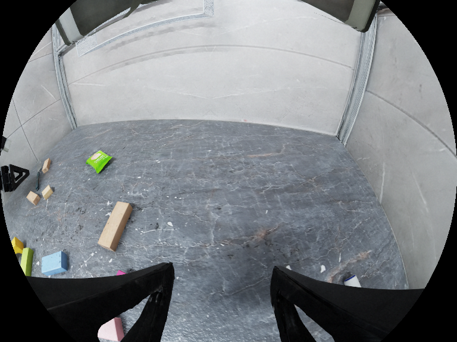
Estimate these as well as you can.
By how much should the gripper move forward to bring its tips level with the natural wood block at 116,222 in cm? Answer in JSON.
=> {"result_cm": 10.1}
how much distance between gripper fingers and pixel 106,231
Use cm. Answer in JSON.
=> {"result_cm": 18.6}
Under 14 cm from my fingertips to pixel 365,269? Answer in JSON.
=> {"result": false}
Please say if the natural wood block at 116,222 is on the left or right of the tool. Answer in JSON.
=> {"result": "left"}
How far left or right should I steer the arm to line up with pixel 155,261 in cm? Answer in JSON. Positive means right.
=> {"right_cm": -8.4}
How far is pixel 155,261 from where the picture was taken in cm? Answer in JSON.
=> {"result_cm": 15.4}
